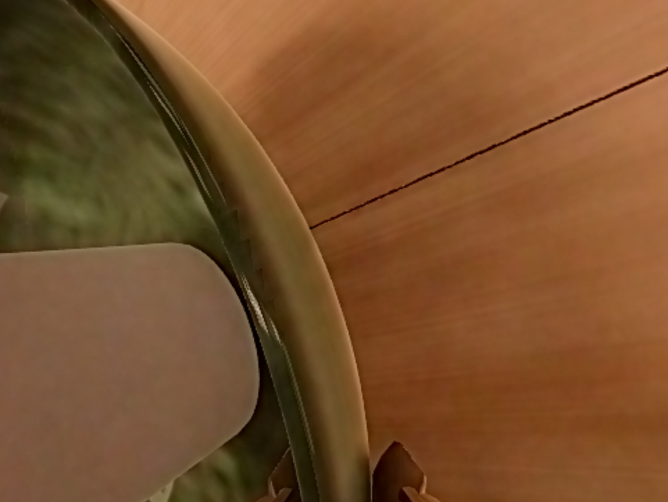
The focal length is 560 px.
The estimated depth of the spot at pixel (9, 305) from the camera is 116mm.
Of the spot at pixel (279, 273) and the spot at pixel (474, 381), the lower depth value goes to the spot at pixel (279, 273).
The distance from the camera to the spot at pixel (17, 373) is 108mm.
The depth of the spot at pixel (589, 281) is 142mm.
